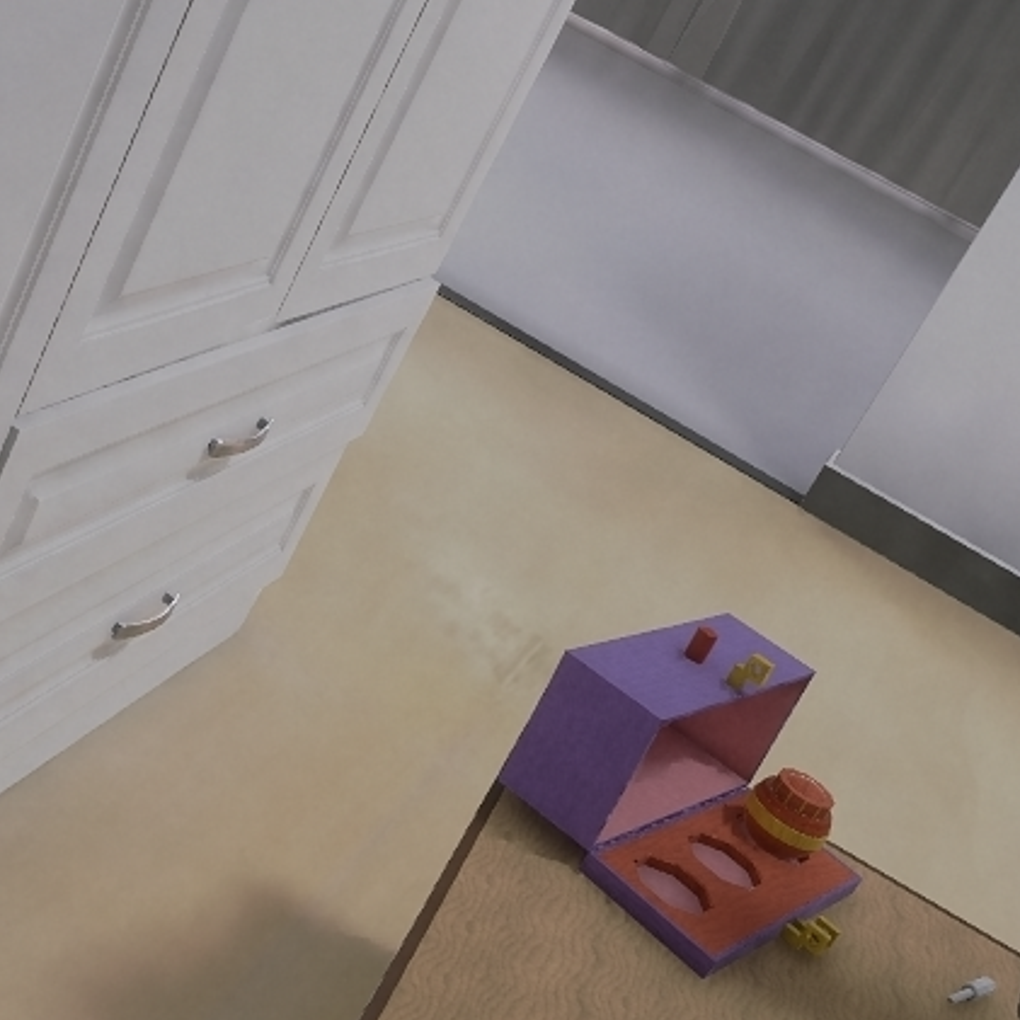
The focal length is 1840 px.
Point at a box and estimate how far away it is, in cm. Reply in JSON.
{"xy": [577, 761], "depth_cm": 124.8}
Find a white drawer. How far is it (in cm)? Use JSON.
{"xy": [73, 478], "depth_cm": 123.9}
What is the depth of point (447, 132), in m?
1.57
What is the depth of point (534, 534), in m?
2.63
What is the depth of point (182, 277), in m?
1.22
